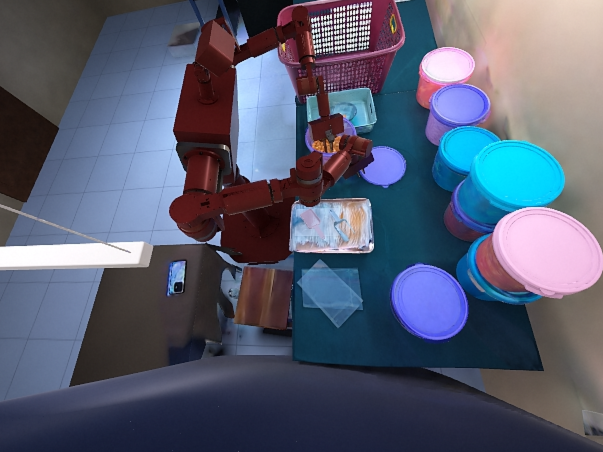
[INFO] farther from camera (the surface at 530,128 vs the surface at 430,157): The surface at 430,157
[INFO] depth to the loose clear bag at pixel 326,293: 107 cm
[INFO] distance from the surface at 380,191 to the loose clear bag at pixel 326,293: 50 cm
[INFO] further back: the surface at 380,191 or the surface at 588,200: The surface at 380,191
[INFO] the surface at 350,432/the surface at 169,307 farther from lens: The surface at 169,307
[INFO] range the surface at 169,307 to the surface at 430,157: 140 cm
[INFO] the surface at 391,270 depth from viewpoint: 108 cm
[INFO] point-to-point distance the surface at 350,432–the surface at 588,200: 92 cm
